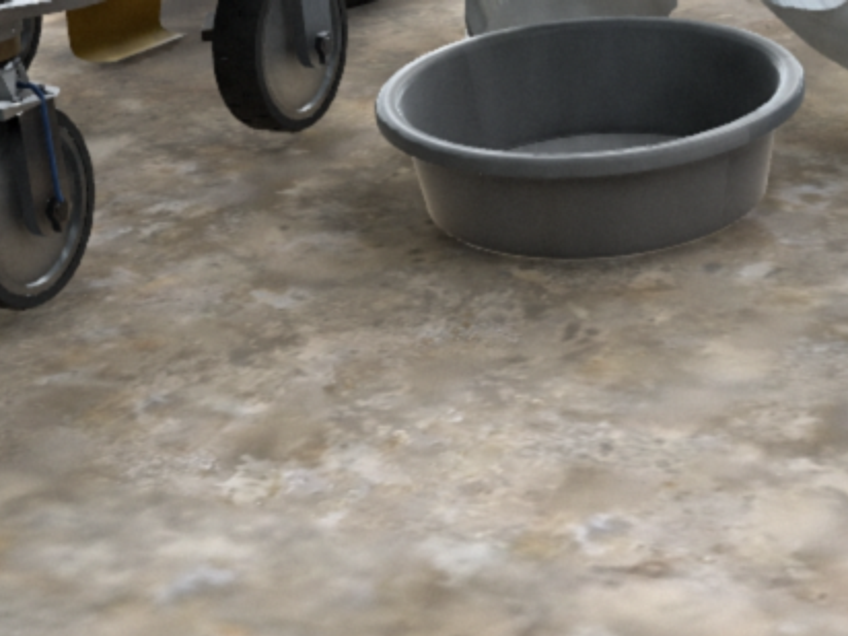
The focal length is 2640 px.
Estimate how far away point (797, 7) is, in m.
2.25
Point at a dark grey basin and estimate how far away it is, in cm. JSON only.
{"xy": [639, 159], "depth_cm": 202.7}
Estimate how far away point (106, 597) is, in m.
1.67
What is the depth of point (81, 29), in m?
2.66
